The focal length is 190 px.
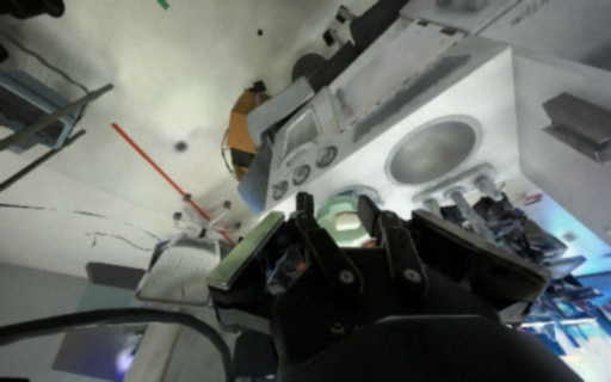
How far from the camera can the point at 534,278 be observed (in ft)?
0.237

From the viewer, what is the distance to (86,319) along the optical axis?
64 mm

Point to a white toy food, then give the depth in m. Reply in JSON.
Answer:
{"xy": [343, 225], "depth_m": 0.387}

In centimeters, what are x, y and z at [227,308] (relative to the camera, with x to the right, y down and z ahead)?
(-3.1, 4.7, 7.4)

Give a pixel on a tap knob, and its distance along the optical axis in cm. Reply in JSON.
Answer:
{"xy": [489, 189], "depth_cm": 35.3}

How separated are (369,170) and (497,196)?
0.771ft

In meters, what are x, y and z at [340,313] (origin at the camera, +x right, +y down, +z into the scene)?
(0.012, 0.043, 0.064)

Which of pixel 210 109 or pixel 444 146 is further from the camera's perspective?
pixel 210 109

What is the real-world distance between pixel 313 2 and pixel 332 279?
115.1cm

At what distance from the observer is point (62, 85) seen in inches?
41.09

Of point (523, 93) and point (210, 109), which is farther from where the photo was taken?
point (210, 109)

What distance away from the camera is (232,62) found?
0.983 meters

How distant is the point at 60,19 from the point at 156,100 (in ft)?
1.392

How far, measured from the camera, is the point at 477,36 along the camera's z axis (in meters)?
0.281

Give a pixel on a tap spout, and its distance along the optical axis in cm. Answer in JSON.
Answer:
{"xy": [481, 228], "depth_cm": 33.6}

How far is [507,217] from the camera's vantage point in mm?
763

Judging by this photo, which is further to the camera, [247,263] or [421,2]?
[421,2]

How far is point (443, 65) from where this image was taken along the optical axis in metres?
0.287

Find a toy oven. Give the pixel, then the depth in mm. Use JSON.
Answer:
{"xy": [289, 148], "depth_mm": 583}

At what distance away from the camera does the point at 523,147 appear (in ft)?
1.085

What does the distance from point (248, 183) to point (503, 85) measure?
1.842 feet
